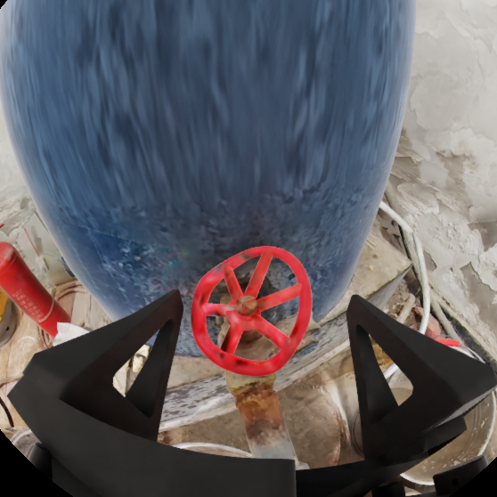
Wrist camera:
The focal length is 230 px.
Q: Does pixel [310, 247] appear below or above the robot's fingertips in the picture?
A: above
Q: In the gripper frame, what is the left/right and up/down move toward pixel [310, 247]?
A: right: 3.5 centimeters / down: 1.5 centimeters
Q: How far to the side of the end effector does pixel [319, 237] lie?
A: right: 4.2 centimeters
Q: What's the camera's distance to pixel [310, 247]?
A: roughly 18.3 centimeters
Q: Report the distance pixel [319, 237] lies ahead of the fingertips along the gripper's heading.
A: roughly 8.0 centimeters
